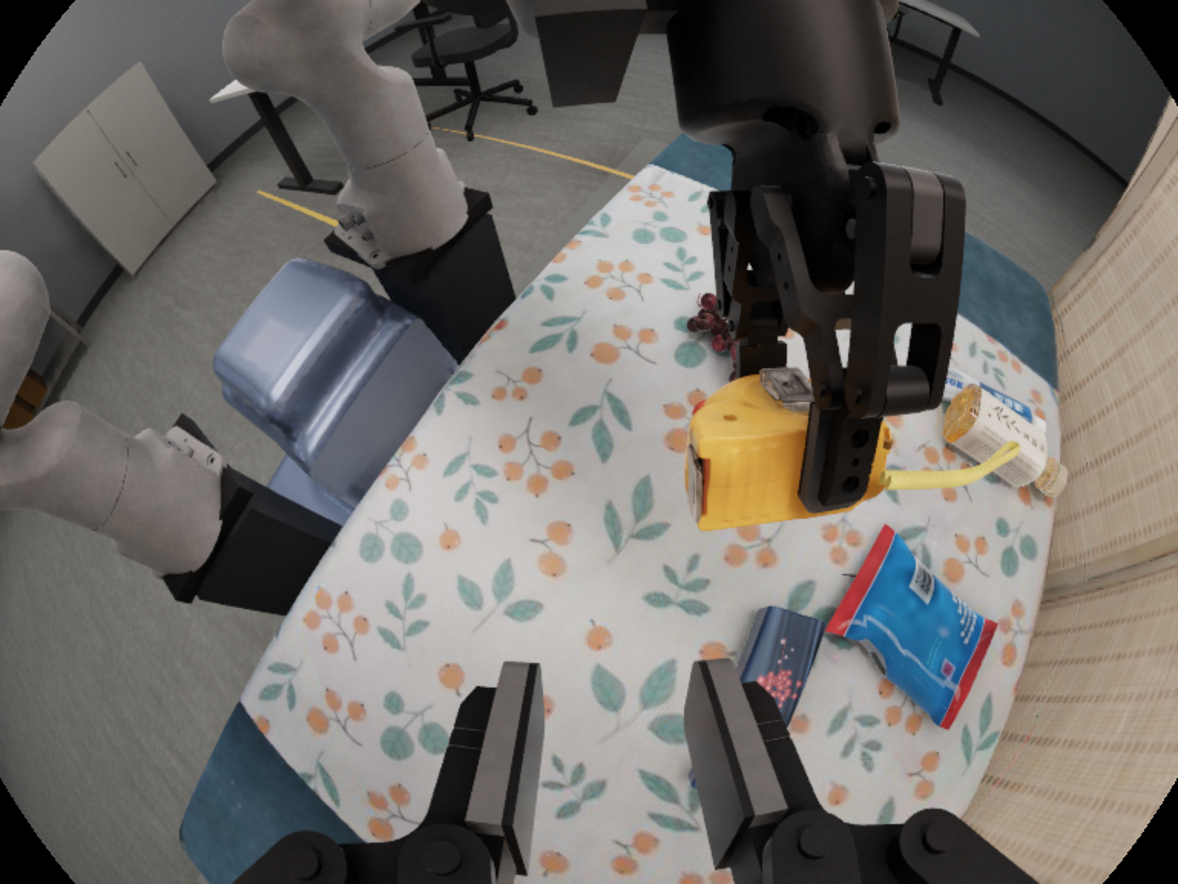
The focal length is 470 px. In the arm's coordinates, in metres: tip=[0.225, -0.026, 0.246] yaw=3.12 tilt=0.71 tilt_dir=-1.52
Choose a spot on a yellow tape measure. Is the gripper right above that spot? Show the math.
Yellow tape measure: at (764, 418)
Spot straight below the gripper: (619, 652)
Offset right in the picture: about 0.049 m
Offset up in the picture: about 0.081 m
Picture right, in the arm's axes = (cos(yaw), sin(yaw)) = (cos(3.12), sin(3.12)) = (-1.000, 0.022)
Picture up, in the arm's axes = (-sin(yaw), cos(yaw)) = (-0.022, -1.000)
Move = offset right * picture right + offset up * picture up = 0.049 * (-1.000, 0.022) + 0.081 * (-0.022, -1.000) = (-0.051, -0.080) m
Target = tip + move = (0.225, -0.026) + (-0.051, -0.080) = (0.174, -0.106) m
Length of the move = sqrt((-0.051)^2 + (-0.080)^2) = 0.095 m
Lined up (within 0.02 m)? 0.095 >= 0.02, so no
